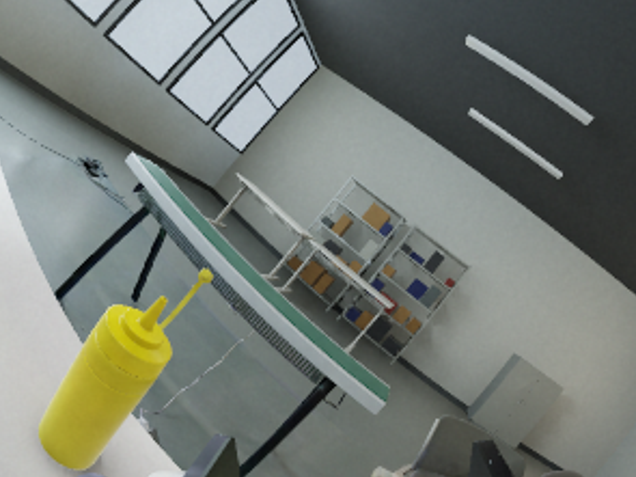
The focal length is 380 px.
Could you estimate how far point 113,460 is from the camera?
312mm

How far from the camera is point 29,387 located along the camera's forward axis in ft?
0.979

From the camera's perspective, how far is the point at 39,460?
242mm

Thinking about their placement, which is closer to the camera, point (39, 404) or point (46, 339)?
point (39, 404)

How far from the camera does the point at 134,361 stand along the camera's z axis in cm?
24.8

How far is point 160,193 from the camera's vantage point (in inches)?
62.09

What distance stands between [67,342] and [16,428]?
16.6 centimetres

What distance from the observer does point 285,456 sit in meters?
1.740

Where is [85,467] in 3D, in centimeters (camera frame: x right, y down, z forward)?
(-21.9, 21.7, 27.0)

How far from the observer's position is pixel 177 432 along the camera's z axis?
1384mm

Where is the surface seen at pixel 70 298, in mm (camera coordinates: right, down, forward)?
(-1157, 319, 1536)

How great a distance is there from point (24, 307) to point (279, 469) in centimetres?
158.9

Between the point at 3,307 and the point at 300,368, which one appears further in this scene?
the point at 300,368

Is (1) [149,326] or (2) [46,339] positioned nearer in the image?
(1) [149,326]

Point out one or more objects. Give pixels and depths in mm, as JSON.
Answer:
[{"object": "yellow squeeze bottle", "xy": [74, 437], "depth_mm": 251}]

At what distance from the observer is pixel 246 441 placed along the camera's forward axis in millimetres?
1656

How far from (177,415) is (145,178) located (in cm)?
104.1

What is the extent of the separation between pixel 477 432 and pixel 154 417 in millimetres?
1190
